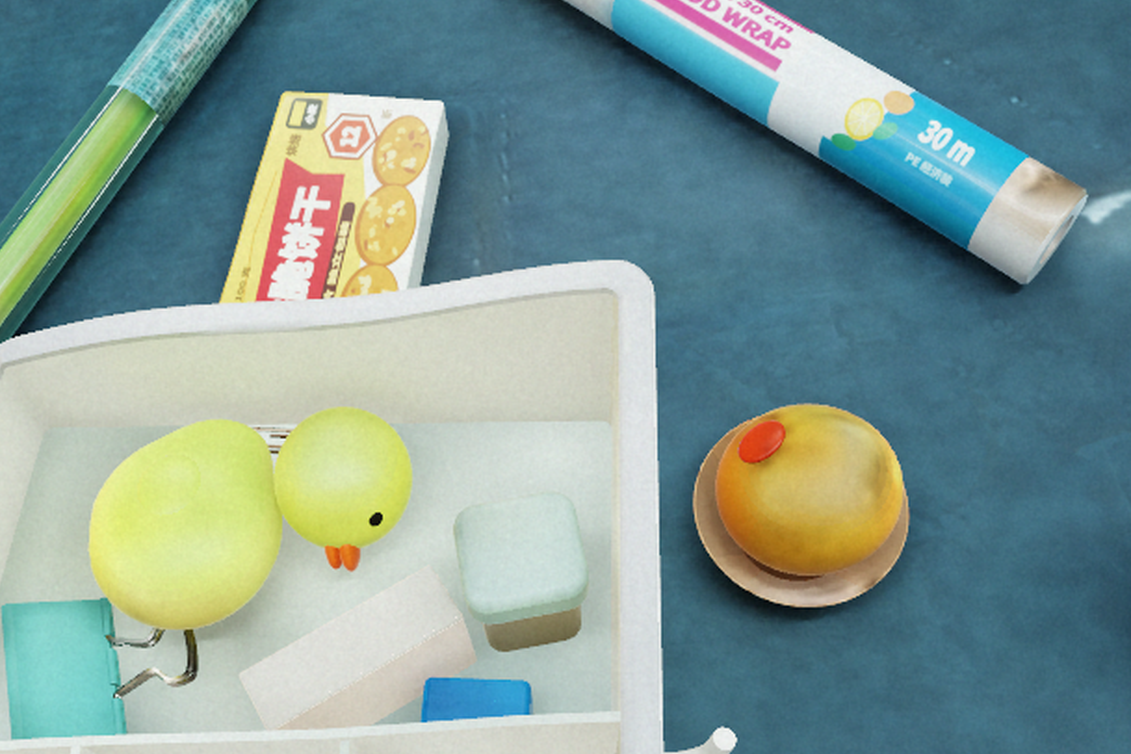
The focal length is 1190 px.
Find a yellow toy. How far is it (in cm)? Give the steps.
Position in the image: (212, 504)
Edges: (91, 564), (406, 447)
Size in the image = √((406 − 91)² + (564 − 447)²) = 336 px
True size ≈ 6.9 cm
Distance = focal length × true size / size in the image = 1190 × 6.9 / 336 = 24.4 cm
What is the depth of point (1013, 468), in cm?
48.6
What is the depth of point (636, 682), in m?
0.200
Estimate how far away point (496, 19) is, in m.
0.591
